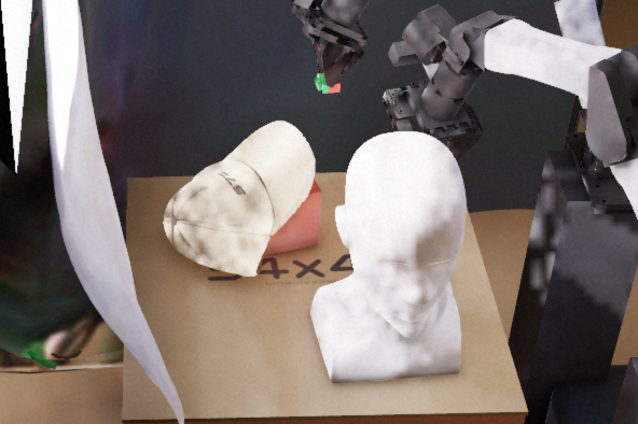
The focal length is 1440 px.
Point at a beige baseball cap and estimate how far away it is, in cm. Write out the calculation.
Position in the image: (280, 157)
Edge pixels: (198, 262), (286, 121)
Size in the image = √((286 - 198)² + (262 - 121)²) = 166 px
Physical size ≈ 24.4 cm
Distance from the camera = focal length × physical size / size in the image = 1440 × 24.4 / 166 = 211.7 cm
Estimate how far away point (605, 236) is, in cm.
228.6
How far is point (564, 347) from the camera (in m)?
2.438
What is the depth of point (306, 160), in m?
2.034
